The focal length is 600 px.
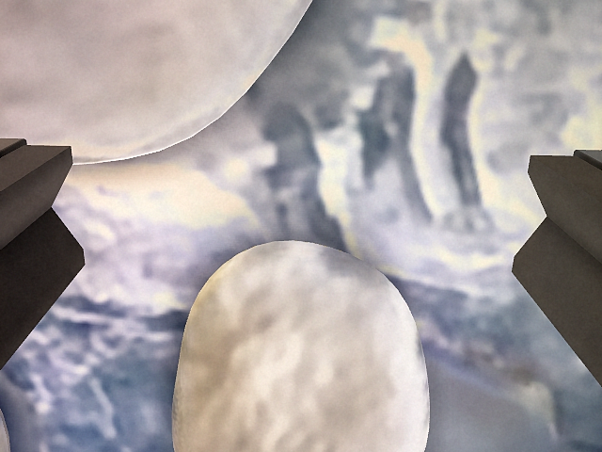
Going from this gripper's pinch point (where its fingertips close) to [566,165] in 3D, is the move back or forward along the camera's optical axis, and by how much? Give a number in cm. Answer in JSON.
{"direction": "back", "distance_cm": 2.0}

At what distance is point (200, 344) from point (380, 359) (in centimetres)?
4.9

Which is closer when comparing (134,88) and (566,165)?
(566,165)

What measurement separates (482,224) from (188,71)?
0.303 feet

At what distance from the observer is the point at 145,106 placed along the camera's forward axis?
14.5 cm

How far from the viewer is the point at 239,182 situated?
0.546 ft

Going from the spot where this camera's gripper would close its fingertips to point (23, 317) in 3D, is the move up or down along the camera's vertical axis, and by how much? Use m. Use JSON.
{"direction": "down", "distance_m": 0.019}

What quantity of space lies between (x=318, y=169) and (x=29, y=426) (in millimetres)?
121

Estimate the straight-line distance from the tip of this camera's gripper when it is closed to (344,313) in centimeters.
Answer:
5.7

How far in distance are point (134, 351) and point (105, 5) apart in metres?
0.099

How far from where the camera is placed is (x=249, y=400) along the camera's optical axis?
0.162m

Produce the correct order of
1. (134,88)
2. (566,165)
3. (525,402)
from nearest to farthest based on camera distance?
(566,165), (134,88), (525,402)

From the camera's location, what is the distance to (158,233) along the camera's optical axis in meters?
0.170

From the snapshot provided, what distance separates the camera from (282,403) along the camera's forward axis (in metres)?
0.163

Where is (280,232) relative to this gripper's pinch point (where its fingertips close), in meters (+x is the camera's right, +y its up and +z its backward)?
(-0.006, -0.008, -0.060)

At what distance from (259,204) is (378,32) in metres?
0.056

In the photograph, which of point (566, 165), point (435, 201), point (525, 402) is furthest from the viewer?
point (525, 402)

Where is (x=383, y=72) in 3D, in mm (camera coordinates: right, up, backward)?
(22, 41, -158)

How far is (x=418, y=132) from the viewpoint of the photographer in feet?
0.536

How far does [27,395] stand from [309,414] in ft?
0.291

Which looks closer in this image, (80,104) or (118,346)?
(80,104)

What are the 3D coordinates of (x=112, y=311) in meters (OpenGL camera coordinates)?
(-0.056, -0.025, -0.177)

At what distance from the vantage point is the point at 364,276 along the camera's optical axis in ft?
0.525

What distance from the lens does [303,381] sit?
161 mm

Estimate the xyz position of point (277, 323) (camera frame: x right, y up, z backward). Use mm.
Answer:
(-6, -26, -158)

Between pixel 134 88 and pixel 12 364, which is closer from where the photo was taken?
pixel 134 88

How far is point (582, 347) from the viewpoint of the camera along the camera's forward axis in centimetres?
7.9
